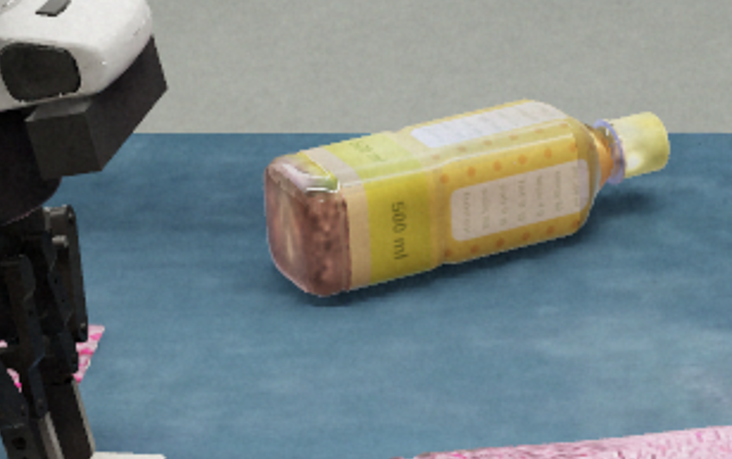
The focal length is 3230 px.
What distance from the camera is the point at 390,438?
1.399 m

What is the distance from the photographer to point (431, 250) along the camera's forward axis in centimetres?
154.4

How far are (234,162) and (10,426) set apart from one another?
0.409 metres

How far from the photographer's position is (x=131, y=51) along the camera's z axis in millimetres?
1280

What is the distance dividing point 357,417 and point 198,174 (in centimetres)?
30.5

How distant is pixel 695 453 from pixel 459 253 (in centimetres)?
22.6

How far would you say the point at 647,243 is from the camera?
157.7 centimetres

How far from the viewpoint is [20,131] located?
1297 mm

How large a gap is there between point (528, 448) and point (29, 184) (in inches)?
9.65

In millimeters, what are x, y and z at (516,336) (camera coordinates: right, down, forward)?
(69, 49, 1488)

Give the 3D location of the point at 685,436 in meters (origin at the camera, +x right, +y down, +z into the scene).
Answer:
(0.137, 0.088, 1.379)

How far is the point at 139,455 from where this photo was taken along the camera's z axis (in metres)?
1.395

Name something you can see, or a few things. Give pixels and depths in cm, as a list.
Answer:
- yellow tea bottle (476, 205): 154.6 cm

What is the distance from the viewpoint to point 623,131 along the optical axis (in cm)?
159.8

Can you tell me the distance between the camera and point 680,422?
1398mm
